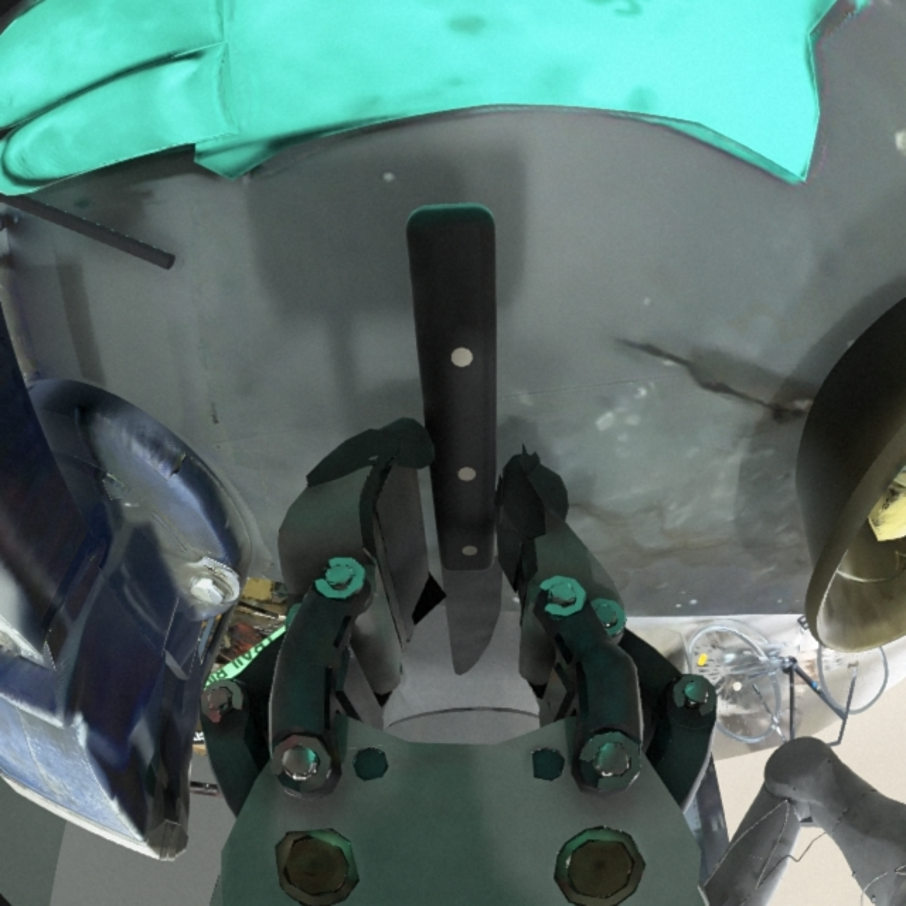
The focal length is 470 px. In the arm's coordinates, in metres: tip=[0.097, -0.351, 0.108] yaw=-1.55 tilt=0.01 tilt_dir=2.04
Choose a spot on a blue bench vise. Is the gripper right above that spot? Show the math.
Blue bench vise: at (176, 528)
Going straight down, the gripper lands at: (464, 422)
Error right in the picture ≈ -0.116 m
Error up in the picture ≈ -0.033 m
Picture right, in the arm's axes = (cos(yaw), sin(yaw)) = (cos(-1.55), sin(-1.55)) = (0.021, -1.000)
Picture up, in the arm's axes = (-sin(yaw), cos(yaw)) = (1.000, 0.021)
Move = error right * picture right + error up * picture up = -0.116 * (0.021, -1.000) + (-0.033) * (1.000, 0.021) = (-0.035, 0.115) m
Goal = tip + move = (0.097, -0.351) + (-0.035, 0.115) = (0.062, -0.236) m
Length of the move = sqrt((-0.035)^2 + 0.115^2) = 0.120 m
Lined up (within 0.02 m)? 0.120 >= 0.02, so no
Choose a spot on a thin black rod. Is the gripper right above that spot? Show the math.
Thin black rod: at (133, 244)
Going straight down, the gripper lands at: (464, 422)
Error right in the picture ≈ -0.092 m
Error up in the picture ≈ 0.074 m
Picture right, in the arm's axes = (cos(yaw), sin(yaw)) = (cos(-1.55), sin(-1.55)) = (0.021, -1.000)
Picture up, in the arm's axes = (-sin(yaw), cos(yaw)) = (1.000, 0.021)
Move = error right * picture right + error up * picture up = -0.092 * (0.021, -1.000) + 0.074 * (1.000, 0.021) = (0.072, 0.094) m
Goal = tip + move = (0.097, -0.351) + (0.072, 0.094) = (0.169, -0.257) m
Length of the move = sqrt(0.072^2 + 0.094^2) = 0.118 m
Lined up (within 0.02 m)? 0.118 >= 0.02, so no
